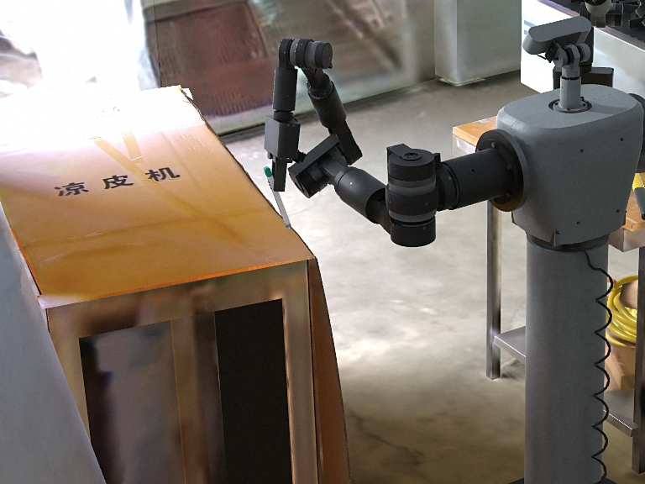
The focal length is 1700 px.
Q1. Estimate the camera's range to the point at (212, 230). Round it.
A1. Roughly 3.7 m from the viewpoint.

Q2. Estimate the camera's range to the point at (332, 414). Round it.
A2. Roughly 3.8 m from the viewpoint.

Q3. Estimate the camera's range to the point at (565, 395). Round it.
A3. Roughly 3.8 m from the viewpoint.

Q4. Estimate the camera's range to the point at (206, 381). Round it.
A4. Roughly 3.6 m from the viewpoint.

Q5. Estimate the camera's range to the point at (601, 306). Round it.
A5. Roughly 3.7 m from the viewpoint.

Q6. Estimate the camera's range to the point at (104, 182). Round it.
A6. Roughly 3.9 m from the viewpoint.

